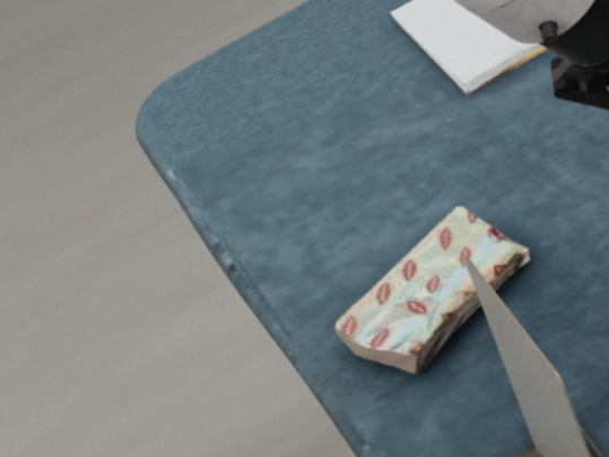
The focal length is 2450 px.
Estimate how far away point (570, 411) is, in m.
1.480
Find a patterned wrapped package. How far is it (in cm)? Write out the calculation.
Position in the image: (433, 298)
Edges: (365, 358), (495, 228)
Apparent size = √((495 − 365)² + (358 − 228)²) = 184 px
Actual size ≈ 14.2 cm
Distance from the camera = focal length × actual size ÷ apparent size = 2450 × 14.2 ÷ 184 = 189.1 cm
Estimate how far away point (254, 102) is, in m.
2.099
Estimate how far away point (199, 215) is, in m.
2.001
